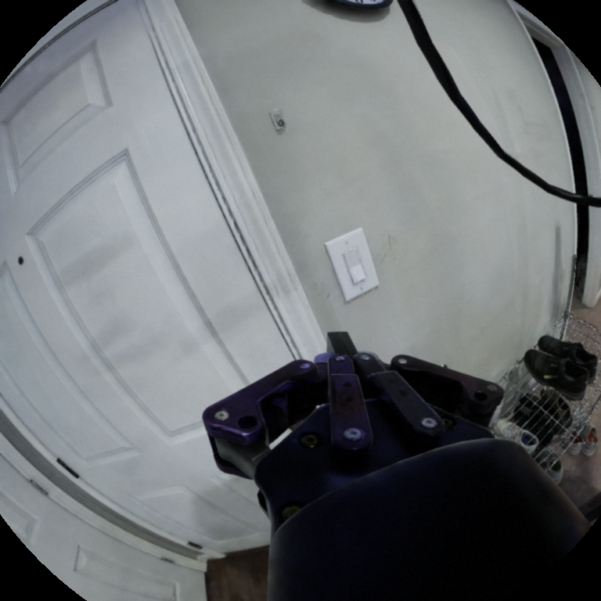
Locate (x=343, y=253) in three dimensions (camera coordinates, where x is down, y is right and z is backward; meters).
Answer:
(-0.086, 0.077, -0.452)

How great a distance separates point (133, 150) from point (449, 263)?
69.8 centimetres

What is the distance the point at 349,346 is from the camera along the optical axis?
14.2cm

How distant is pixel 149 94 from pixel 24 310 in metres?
0.54

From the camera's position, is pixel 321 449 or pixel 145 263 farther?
pixel 145 263

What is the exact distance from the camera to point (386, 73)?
1.155ft

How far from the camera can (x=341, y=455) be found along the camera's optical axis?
2.46 inches

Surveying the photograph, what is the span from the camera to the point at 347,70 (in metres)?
0.34

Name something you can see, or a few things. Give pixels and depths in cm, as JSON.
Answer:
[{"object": "black shoe", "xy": [566, 386], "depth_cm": 49.0}, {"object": "light switch rocker", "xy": [358, 276], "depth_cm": 47.1}]

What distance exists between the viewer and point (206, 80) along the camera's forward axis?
29.1cm

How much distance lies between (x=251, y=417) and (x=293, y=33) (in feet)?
1.92

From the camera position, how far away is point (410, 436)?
6.8cm

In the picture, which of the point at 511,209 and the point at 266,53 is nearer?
the point at 266,53

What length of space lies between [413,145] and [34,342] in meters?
0.96

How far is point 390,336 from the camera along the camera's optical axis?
55.4 centimetres

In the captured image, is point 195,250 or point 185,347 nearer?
point 195,250

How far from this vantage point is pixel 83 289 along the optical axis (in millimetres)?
365

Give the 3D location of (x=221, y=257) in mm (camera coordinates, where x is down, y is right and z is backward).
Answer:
(-73, -135, -419)
